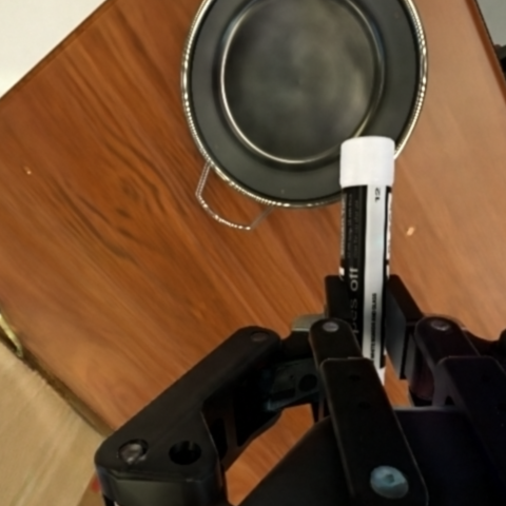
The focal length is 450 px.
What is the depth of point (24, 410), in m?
0.313
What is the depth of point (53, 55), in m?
0.238
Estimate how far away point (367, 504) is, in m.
0.070
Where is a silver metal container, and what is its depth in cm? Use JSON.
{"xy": [297, 63], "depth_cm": 23.1}
